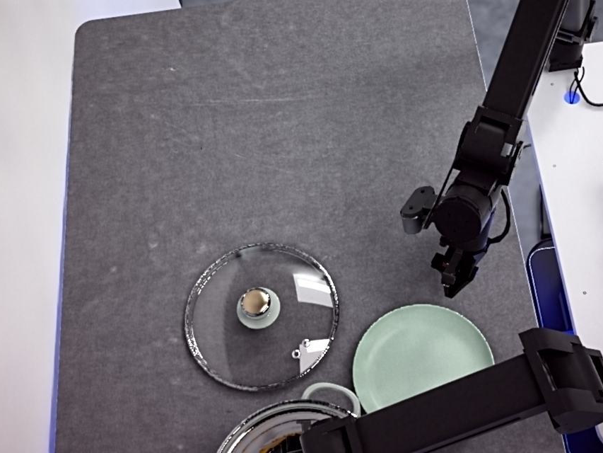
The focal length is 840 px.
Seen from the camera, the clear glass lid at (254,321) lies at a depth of 1.2 m.
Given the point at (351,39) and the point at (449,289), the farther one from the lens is the point at (351,39).
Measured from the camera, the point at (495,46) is 2.4 m away.
